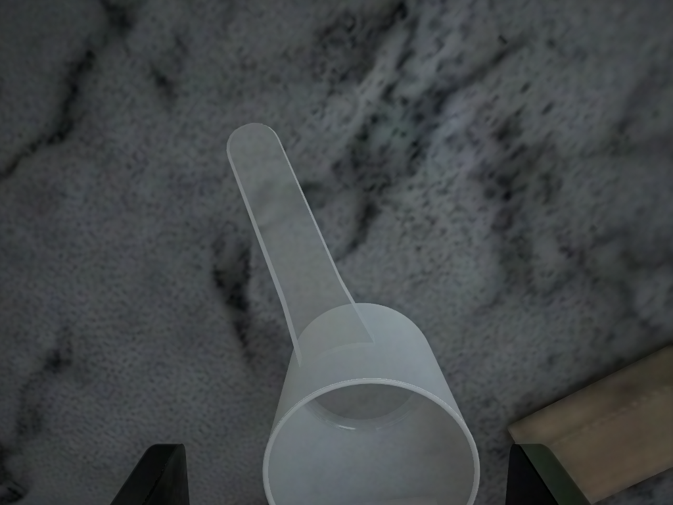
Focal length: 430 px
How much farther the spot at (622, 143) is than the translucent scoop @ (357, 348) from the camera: 0.022m.
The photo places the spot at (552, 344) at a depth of 0.135m.
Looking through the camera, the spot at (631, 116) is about 0.120m away.
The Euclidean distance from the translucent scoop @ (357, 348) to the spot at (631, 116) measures 0.099m.
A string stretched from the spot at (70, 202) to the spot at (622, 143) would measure 0.159m.
